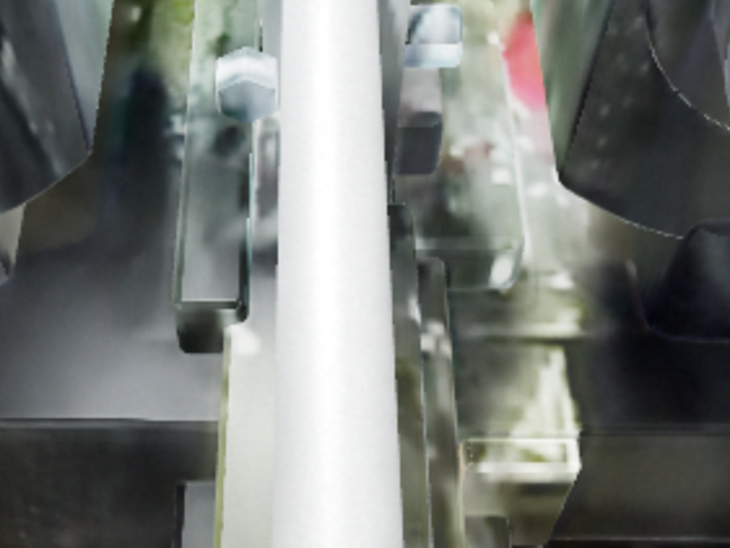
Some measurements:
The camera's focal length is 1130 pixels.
How far back from the lens is the spot at pixel (300,138) in inches? It's about 5.4 in away.
For this image, determine the depth of the spot at pixel (359,333). (in inches) I'd say 4.7 in.
What's the camera's distance to the spot at pixel (284,440) in inches? It's roughly 4.5 in from the lens.
Along the viewing direction, how far away is the spot at pixel (591,19) in inches? It's about 6.9 in away.
